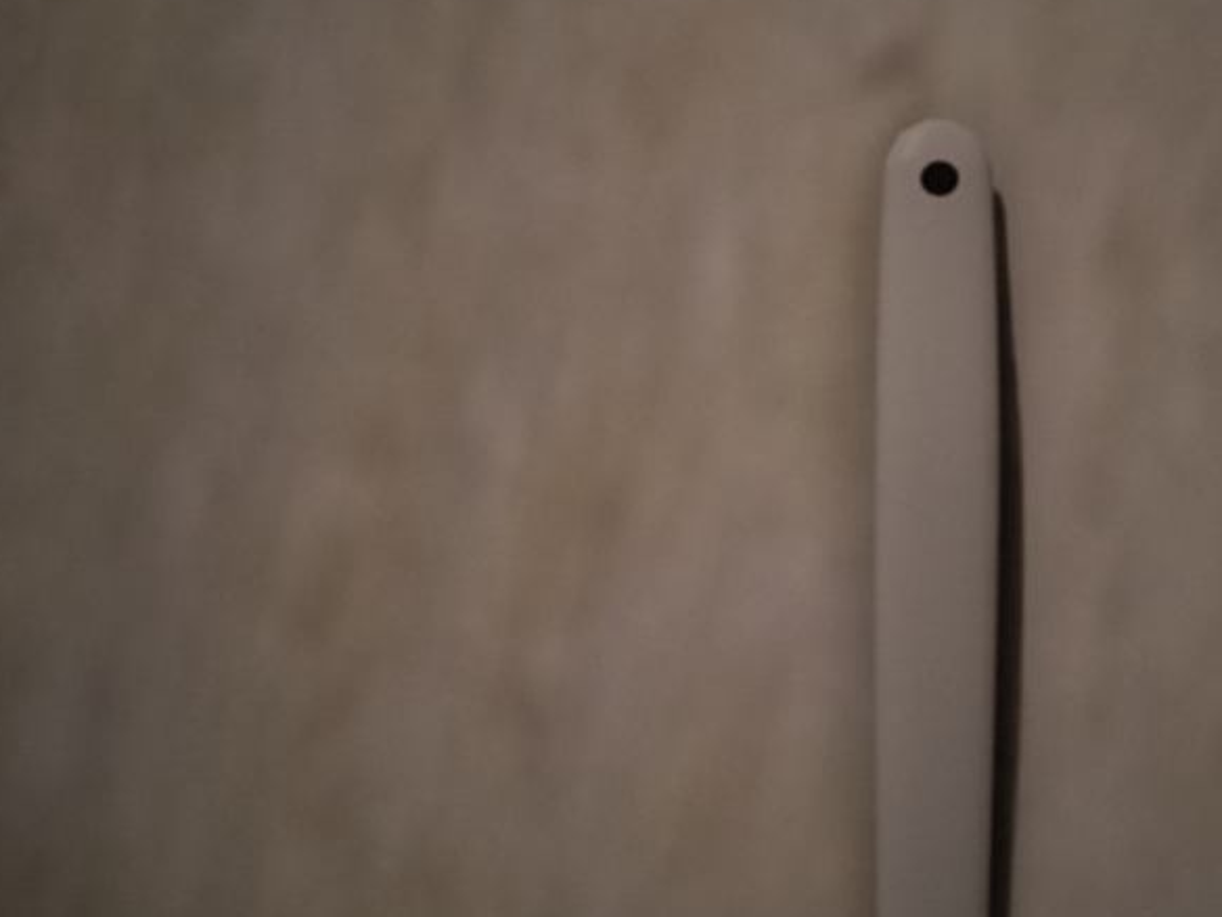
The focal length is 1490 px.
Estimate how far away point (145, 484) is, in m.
0.170
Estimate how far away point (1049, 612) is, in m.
0.169
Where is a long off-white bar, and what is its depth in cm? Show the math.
Pixel: (948, 683)
Edges: (875, 680), (996, 680)
Apparent size = 996 - 875 = 121 px
Real size ≈ 1.3 cm
Depth = focal length × real size / apparent size = 1490 × 1.3 / 121 = 16.0 cm
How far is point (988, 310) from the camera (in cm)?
16.2
